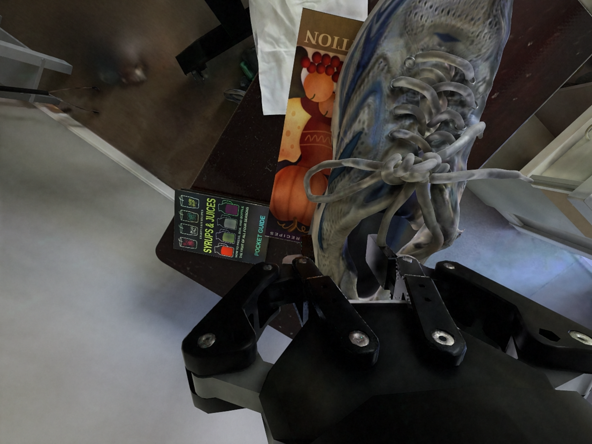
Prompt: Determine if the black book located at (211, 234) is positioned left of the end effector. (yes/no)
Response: yes

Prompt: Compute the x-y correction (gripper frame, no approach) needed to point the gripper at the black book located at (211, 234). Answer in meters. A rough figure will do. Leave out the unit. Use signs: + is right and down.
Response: (-0.22, 0.13)

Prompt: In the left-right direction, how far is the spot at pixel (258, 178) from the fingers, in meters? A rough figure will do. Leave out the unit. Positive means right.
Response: -0.11

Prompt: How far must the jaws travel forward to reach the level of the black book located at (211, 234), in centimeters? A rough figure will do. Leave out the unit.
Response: 34

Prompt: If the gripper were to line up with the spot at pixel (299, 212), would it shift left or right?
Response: left

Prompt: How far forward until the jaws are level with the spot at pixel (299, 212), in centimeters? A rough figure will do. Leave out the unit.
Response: 8

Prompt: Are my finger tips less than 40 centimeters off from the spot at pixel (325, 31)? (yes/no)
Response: yes

